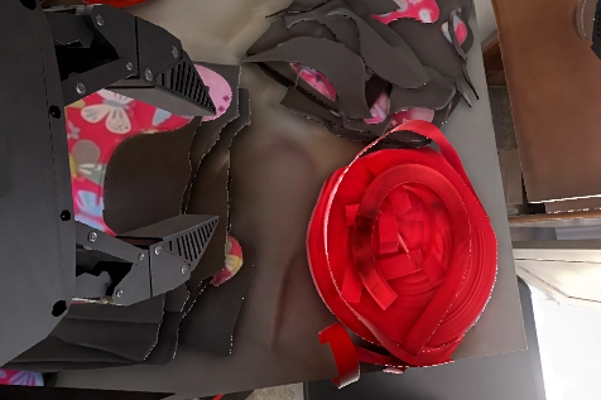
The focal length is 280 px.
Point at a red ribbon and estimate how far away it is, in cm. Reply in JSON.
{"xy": [412, 231], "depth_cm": 30.0}
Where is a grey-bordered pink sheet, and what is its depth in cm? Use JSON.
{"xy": [210, 126], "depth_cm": 25.3}
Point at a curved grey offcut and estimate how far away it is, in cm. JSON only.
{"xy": [342, 62], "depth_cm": 30.4}
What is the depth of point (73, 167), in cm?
22.8
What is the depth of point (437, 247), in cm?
28.3
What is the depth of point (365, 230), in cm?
26.4
